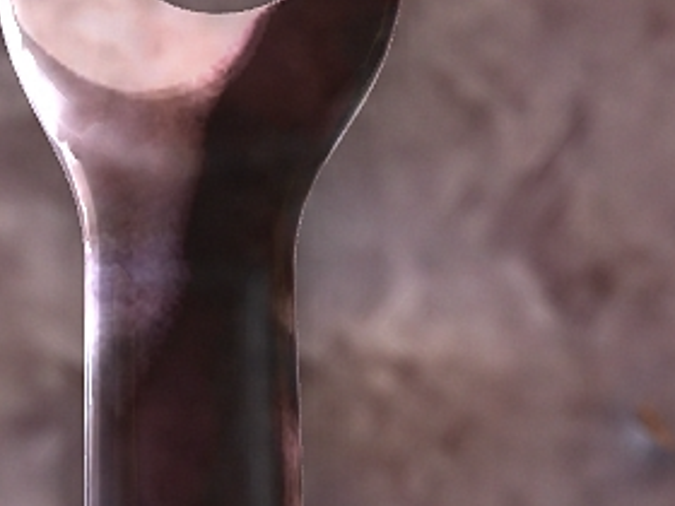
Prompt: If I'm looking through this camera, how far away is the point at column 278, row 459?
Response: 8.9 centimetres

Prompt: Guess how far the open-end wrench at column 210, row 102 is from the lens.
Response: 9.2 centimetres

Prompt: How far away from the viewer does the point at column 401, row 386 sit?
Response: 12.7 centimetres

Prompt: Depth reading at the point at column 519, row 365?
Response: 12.8 centimetres

Prompt: Estimate the distance between the camera and the point at column 75, row 321.
Response: 12.4 centimetres

Prompt: Between the point at column 278, row 459 and the point at column 519, row 365, how far is it?
Response: 4.5 centimetres

